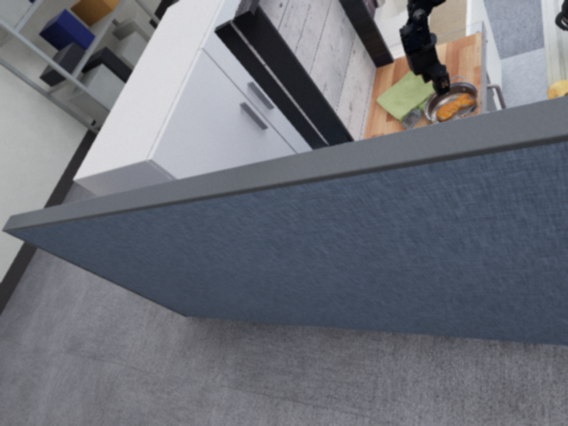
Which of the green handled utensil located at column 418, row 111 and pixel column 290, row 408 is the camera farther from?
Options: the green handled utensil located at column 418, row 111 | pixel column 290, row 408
pixel column 290, row 408
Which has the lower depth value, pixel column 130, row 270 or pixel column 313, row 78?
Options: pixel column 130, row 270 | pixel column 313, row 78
pixel column 313, row 78
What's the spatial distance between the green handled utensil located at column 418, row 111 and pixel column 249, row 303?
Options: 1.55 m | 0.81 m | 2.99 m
0.81 m
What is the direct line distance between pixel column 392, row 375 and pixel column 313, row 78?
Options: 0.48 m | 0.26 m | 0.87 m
0.87 m
